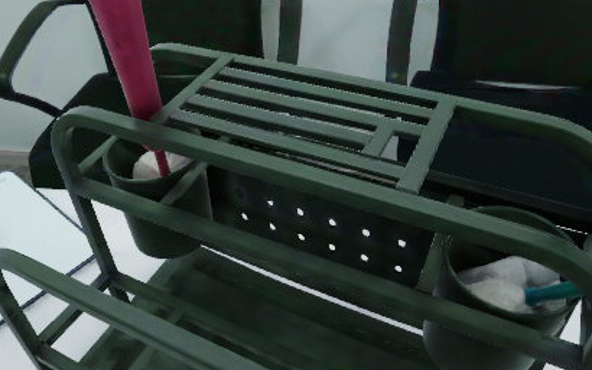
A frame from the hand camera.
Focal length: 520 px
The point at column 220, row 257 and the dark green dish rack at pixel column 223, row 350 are 29 cm apart.
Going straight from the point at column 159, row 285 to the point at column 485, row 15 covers 91 cm.
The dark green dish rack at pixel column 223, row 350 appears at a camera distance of 24 cm.
